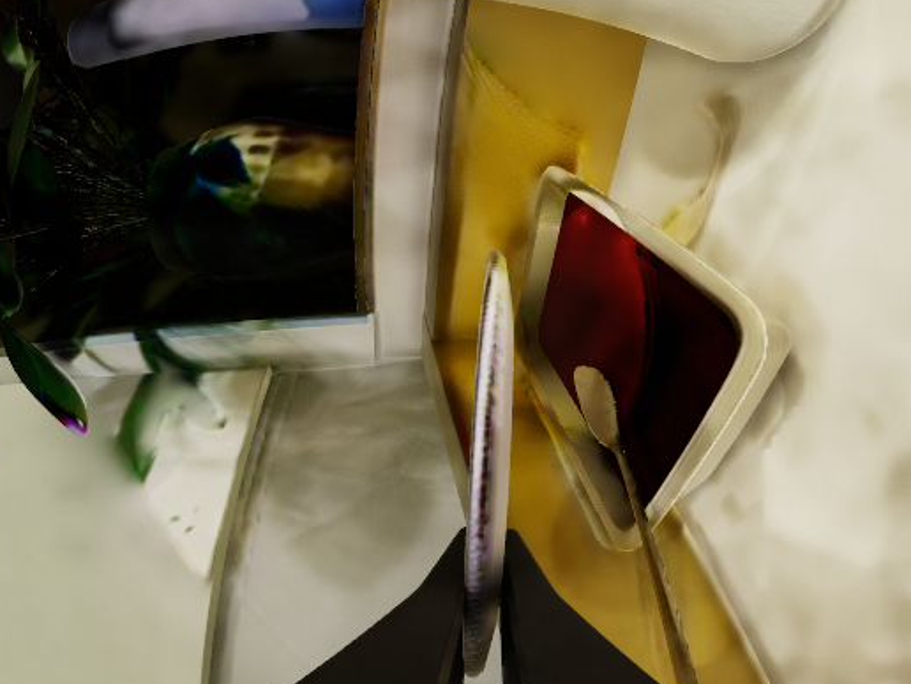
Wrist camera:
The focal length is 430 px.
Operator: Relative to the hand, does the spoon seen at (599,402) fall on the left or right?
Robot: Right
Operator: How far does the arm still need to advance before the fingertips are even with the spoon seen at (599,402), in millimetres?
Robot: 129 millimetres
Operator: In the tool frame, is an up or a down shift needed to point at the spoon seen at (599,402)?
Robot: Down
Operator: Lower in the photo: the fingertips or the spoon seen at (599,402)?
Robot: The fingertips
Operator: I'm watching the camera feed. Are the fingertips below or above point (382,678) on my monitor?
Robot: Above
